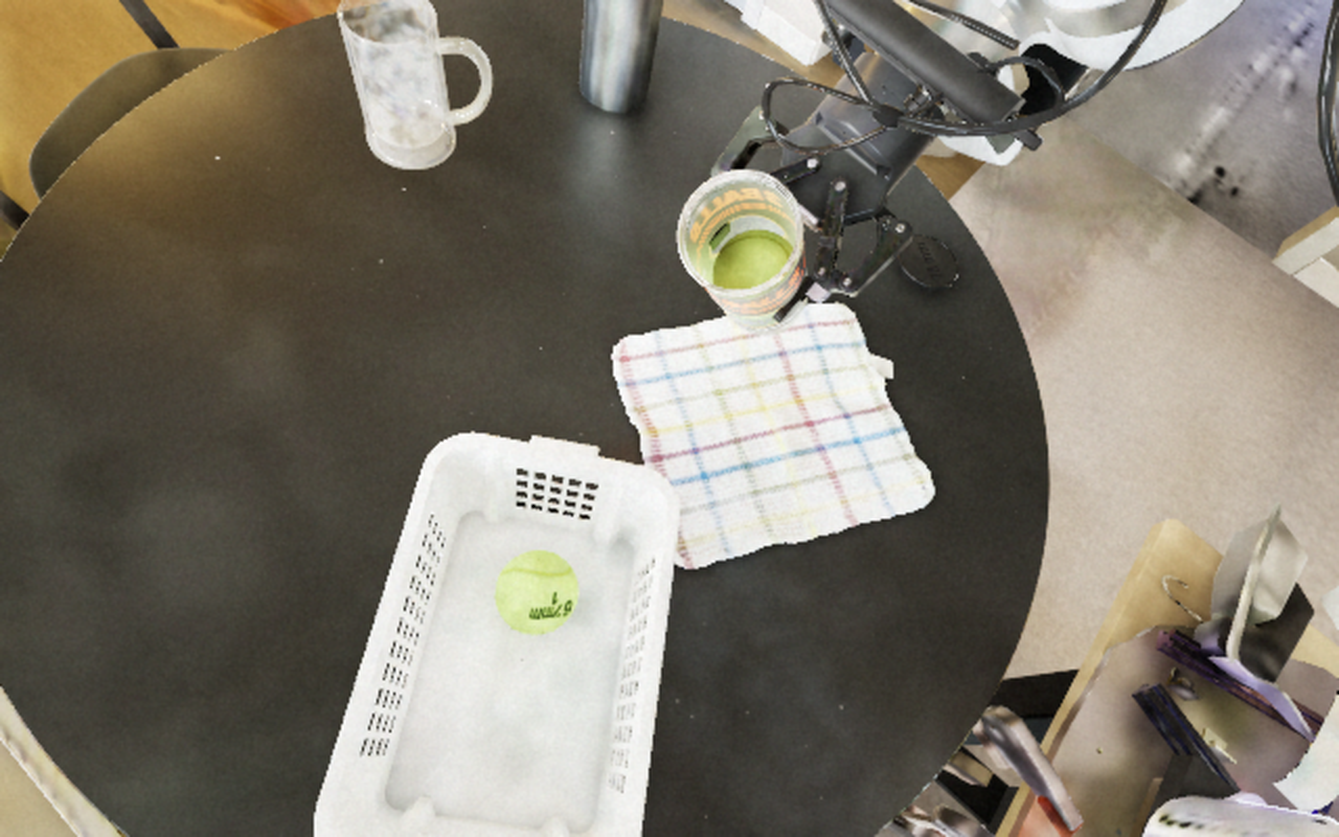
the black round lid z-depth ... 82.8 centimeters.
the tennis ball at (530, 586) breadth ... 6.4 centimeters.
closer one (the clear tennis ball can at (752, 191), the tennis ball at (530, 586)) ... The clear tennis ball can.
